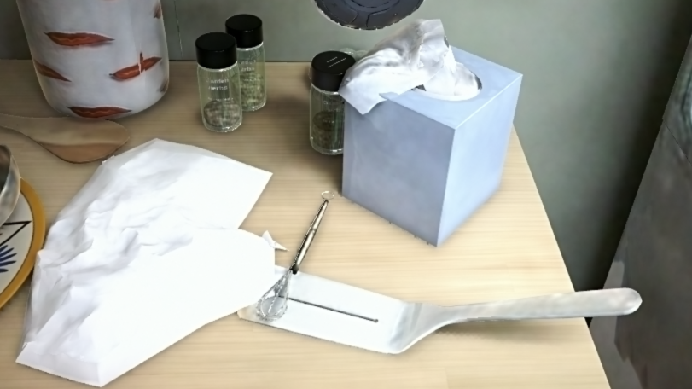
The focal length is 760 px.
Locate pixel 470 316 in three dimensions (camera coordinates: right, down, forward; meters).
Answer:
(0.094, 0.092, 0.569)

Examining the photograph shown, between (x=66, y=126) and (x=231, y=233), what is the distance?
0.879ft

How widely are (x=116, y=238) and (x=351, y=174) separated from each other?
21.5 centimetres

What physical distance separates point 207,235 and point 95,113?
25.9 centimetres

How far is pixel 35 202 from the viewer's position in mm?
686

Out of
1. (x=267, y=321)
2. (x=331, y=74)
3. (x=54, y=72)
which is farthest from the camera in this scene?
(x=54, y=72)

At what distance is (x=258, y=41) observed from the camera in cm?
78.8

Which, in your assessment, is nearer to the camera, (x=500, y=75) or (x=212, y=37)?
(x=500, y=75)

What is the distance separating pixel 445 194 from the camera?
2.099ft

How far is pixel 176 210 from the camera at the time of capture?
64.2 cm

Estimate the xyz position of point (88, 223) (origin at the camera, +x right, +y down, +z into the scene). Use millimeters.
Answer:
(-214, 24, 640)

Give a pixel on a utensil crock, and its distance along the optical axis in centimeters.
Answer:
(106, 40), 75.3 centimeters

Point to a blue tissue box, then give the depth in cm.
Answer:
(450, 168), 62.2 cm

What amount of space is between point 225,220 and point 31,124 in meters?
0.269

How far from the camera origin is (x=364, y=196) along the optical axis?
0.709m

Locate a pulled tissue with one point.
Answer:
[392,59]

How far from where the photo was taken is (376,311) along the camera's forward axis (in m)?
0.618

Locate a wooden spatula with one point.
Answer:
[61,139]

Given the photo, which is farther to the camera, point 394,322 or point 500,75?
point 500,75

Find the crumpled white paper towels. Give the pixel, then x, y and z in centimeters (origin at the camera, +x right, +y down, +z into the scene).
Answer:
[174, 209], at (-14.4, 1.3, 64.2)

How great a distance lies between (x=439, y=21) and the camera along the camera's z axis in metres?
0.701

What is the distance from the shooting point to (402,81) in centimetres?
64.5

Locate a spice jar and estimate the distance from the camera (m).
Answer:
(223, 86), 0.768 m
